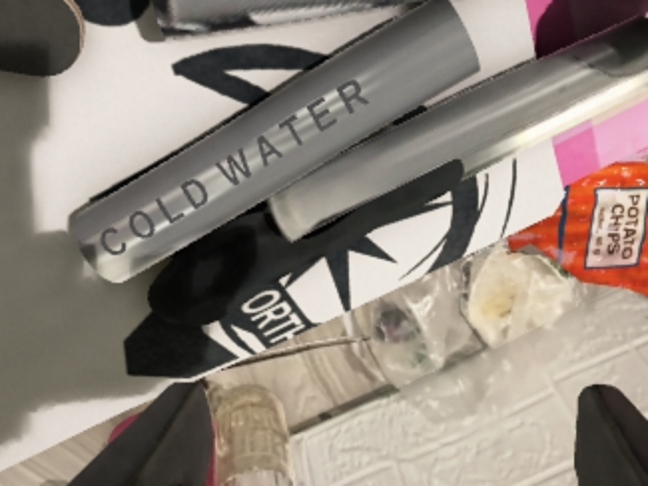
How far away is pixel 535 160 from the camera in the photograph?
0.25 metres

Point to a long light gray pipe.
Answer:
[495,120]

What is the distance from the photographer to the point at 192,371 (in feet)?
0.97

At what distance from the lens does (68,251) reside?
247 mm

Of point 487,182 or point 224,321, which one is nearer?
point 487,182

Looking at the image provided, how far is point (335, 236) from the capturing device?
25.0 cm

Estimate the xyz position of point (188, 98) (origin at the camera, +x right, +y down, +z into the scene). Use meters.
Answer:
(-0.048, -0.052, 0.215)

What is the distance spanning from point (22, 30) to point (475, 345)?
640mm

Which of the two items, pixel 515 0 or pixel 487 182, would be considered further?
pixel 487 182

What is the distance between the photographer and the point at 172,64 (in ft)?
0.68

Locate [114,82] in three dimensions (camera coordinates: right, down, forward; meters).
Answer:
(-0.071, -0.055, 0.209)

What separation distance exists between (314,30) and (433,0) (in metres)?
0.04

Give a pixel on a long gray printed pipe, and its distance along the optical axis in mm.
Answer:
(128, 243), 214 mm

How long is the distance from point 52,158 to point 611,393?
19.9 centimetres

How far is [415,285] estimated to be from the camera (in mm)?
653

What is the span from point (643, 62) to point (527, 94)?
0.04 m

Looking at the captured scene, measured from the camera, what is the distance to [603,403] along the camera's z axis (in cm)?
8.8

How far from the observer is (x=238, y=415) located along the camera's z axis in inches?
27.95

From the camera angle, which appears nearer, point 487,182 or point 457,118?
point 457,118
